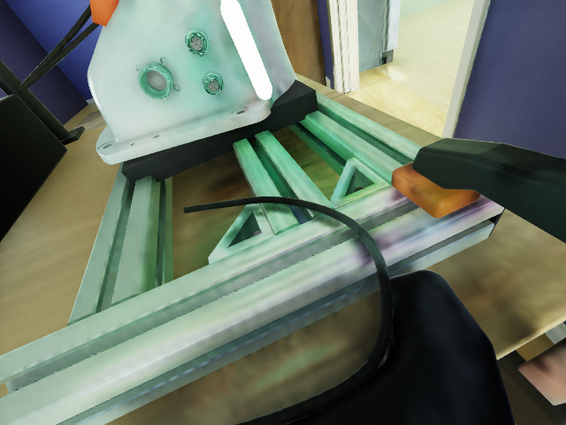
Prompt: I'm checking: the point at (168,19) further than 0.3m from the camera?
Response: no

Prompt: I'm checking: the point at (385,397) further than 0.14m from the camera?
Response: no

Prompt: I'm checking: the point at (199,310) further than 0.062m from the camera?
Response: yes

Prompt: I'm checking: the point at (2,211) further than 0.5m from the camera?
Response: no

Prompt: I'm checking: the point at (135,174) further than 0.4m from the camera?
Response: no

